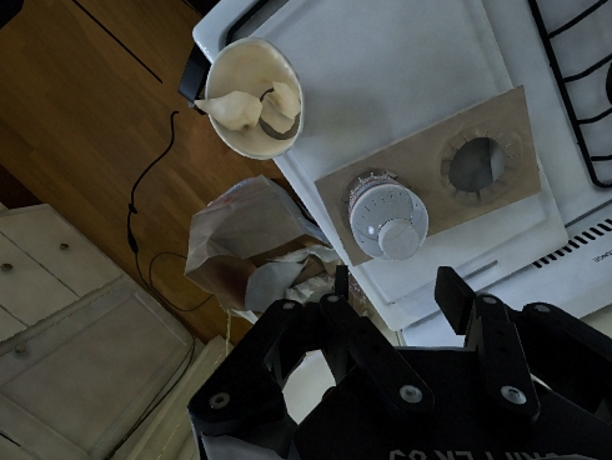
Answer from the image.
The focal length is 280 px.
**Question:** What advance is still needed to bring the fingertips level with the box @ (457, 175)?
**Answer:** 22.7cm

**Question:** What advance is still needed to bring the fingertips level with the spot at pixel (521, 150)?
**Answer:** 15.2cm

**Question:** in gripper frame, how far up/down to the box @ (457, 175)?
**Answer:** up 3.7cm

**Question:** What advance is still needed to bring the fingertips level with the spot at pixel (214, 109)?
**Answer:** 11.9cm

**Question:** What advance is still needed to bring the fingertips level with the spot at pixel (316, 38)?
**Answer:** 23.3cm

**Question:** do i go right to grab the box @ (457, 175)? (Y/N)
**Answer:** Y

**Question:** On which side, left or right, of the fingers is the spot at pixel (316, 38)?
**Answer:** left

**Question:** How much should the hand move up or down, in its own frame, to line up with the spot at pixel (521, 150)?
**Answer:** up 6.8cm

